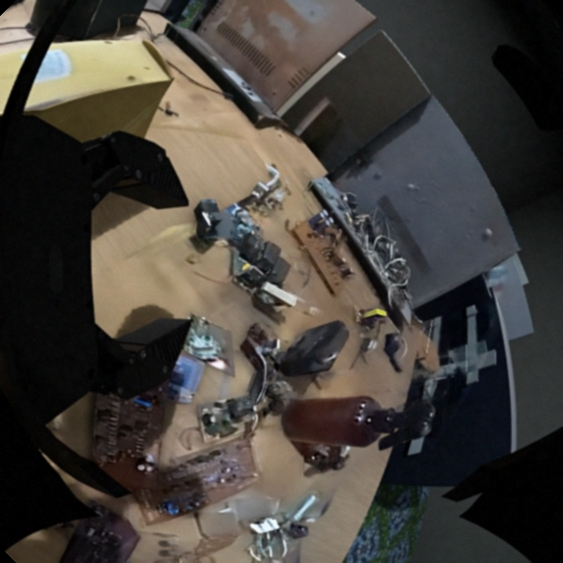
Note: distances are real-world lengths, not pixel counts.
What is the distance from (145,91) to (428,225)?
0.60 m

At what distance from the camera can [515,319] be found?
119.4cm

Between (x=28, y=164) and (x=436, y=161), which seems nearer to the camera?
(x=28, y=164)

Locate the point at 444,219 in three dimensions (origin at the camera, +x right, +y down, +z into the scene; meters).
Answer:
(0.379, -0.144, 0.528)

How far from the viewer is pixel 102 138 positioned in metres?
0.09

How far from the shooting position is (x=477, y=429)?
0.79 metres

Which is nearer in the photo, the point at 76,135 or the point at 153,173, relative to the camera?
the point at 153,173

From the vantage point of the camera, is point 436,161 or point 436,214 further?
point 436,214

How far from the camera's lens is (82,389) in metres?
0.06

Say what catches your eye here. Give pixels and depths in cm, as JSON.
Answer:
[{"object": "brown panel", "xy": [271, 47], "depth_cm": 46.4}, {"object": "reddish-brown bottle", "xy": [310, 427], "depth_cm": 28.2}, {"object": "black power adapter", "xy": [324, 347], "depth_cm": 31.6}, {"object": "brown circuit board", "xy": [177, 490], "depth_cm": 20.7}]

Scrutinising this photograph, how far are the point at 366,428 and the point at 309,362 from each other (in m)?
0.10

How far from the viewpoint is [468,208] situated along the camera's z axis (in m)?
0.49

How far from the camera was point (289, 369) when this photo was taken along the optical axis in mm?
337

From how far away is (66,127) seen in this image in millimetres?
139

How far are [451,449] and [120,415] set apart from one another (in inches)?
49.09

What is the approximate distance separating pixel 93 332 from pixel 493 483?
9.6 centimetres

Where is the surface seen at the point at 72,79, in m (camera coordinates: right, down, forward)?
(-0.165, -0.160, 0.120)

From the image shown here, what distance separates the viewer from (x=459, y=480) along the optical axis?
2.321 feet
